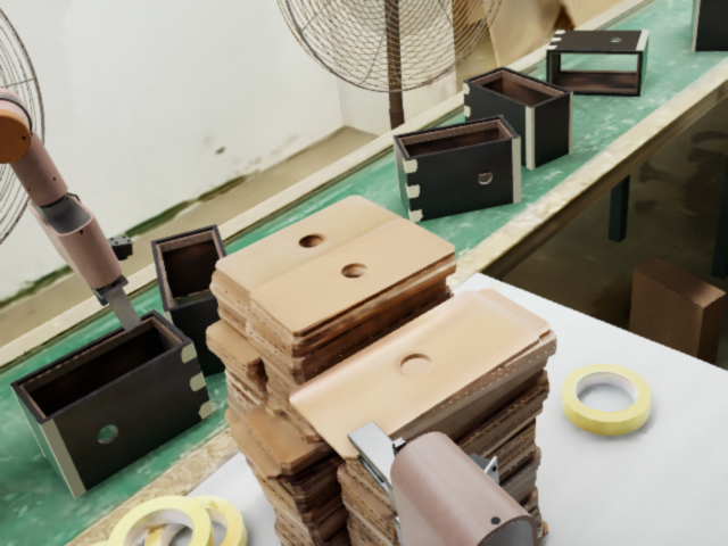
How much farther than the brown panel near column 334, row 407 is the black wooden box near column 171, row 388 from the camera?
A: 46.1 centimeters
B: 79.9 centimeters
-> A
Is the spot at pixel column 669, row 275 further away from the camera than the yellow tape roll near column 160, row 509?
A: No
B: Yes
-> B
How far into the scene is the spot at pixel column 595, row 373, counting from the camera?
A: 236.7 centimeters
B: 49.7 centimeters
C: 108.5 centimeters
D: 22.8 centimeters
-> C
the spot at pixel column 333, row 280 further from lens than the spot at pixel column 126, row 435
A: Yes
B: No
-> B
